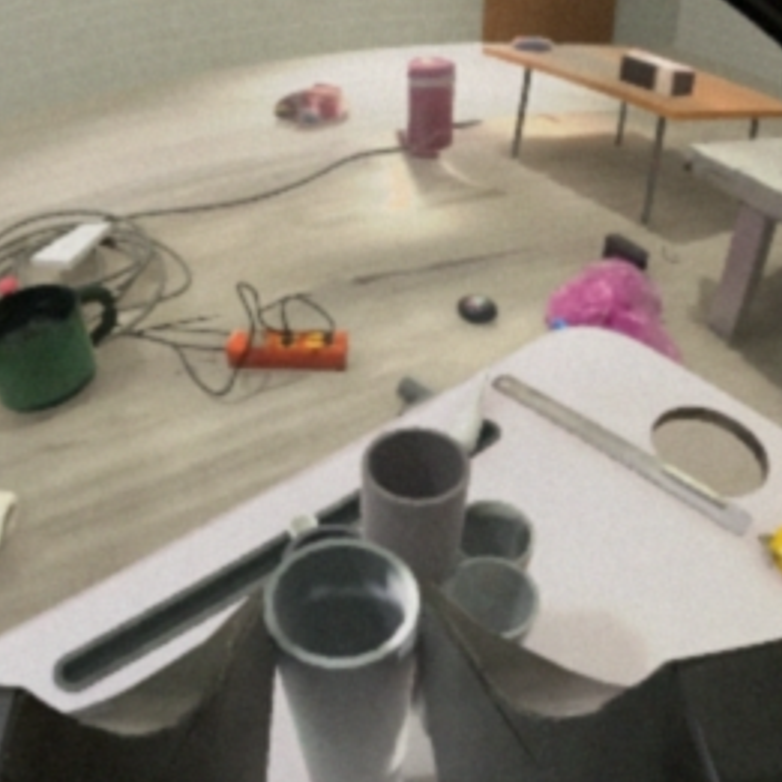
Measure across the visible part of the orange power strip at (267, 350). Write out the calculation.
Real size ≈ 16.0 cm
Edge pixels: (225, 350), (346, 350)
Apparent size = 346 - 225 = 121 px
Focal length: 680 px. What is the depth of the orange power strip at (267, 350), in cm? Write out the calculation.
Depth = focal length × real size / apparent size = 680 × 16.0 / 121 = 89.9 cm
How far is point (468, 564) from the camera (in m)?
0.22
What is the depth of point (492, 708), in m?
0.08
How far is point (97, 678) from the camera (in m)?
0.29
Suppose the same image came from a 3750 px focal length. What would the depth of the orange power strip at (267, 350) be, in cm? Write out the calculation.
Depth = focal length × real size / apparent size = 3750 × 16.0 / 121 = 495.9 cm
